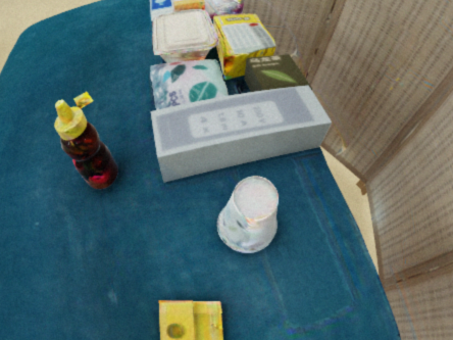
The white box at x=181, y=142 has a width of 10.2 centimeters.
